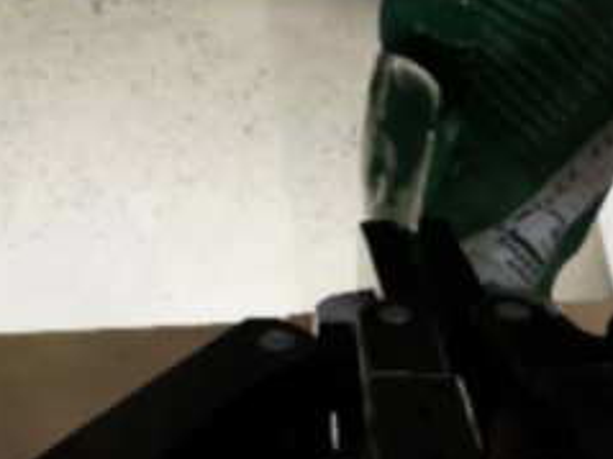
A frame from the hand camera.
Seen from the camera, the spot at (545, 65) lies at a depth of 19.9 cm.
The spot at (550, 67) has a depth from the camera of 20.0 cm.
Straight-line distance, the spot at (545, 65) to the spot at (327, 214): 49.3 cm.
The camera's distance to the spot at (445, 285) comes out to 14.1 cm.
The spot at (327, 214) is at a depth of 69.0 cm.
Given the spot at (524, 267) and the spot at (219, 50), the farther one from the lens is the spot at (219, 50).
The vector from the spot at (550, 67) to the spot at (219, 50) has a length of 52.4 cm.
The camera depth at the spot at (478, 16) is 18.3 cm.
